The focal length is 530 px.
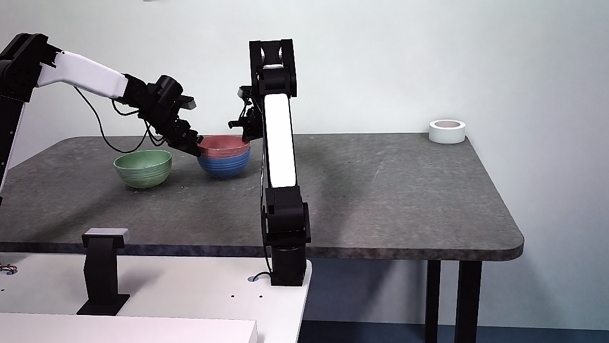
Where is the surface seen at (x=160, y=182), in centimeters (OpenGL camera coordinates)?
(-37.4, -2.9, -138.2)

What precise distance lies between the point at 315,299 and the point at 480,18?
114.2cm

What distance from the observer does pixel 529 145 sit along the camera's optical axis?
5.625ft

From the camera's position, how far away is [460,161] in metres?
1.472

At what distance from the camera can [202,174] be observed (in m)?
1.467

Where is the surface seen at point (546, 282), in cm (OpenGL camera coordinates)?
(85.3, -39.2, -188.2)

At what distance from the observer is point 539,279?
6.171 ft

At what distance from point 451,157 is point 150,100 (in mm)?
826

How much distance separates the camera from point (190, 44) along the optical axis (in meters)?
1.728

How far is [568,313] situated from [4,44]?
7.145 feet

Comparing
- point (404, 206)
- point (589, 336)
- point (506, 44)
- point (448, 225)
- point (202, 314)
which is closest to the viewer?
point (202, 314)

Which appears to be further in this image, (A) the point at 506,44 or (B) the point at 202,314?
(A) the point at 506,44

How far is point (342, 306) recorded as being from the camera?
6.616 ft

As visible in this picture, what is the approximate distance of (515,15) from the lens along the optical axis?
1.582 m

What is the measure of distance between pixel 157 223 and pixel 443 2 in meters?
1.049

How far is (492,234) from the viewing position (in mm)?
1068

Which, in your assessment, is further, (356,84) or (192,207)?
(356,84)
